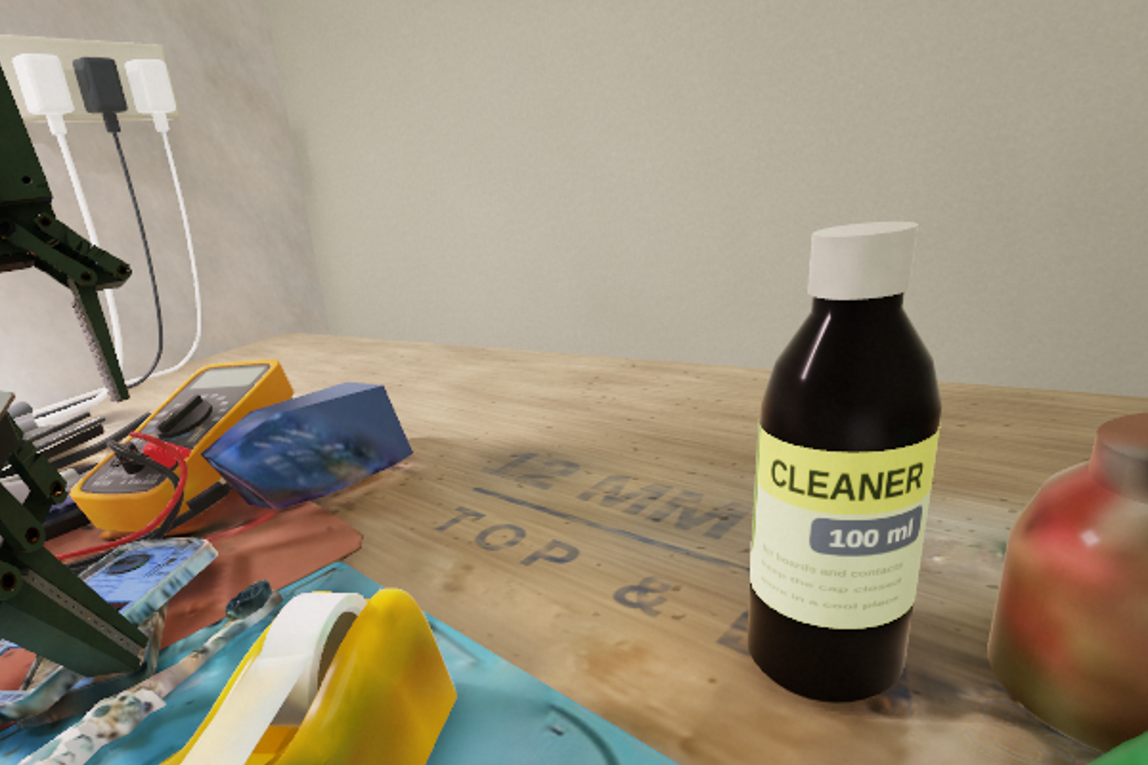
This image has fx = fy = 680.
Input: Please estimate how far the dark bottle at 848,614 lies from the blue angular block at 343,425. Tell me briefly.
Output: Roughly 13.7 inches in a straight line.
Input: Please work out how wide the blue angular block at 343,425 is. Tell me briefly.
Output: 2.9 inches
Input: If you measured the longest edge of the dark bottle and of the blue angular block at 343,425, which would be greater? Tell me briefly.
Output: It'd be the dark bottle.
